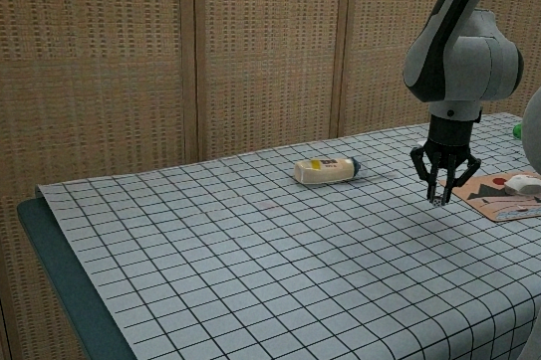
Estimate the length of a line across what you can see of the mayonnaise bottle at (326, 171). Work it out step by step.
True size ≈ 12.7 cm
Opposite edges: (293, 171), (353, 171)
Size in pixels = 353 - 293 = 60 px
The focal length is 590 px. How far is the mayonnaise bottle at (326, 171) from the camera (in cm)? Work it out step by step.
Distance = focal length × true size / size in pixels = 590 × 12.7 / 60 = 124.9 cm
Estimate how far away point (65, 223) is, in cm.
101.2
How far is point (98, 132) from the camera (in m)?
1.431
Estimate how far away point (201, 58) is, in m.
1.480
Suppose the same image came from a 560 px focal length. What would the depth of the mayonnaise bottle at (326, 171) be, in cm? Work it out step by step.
Distance = focal length × true size / size in pixels = 560 × 12.7 / 60 = 118.5 cm
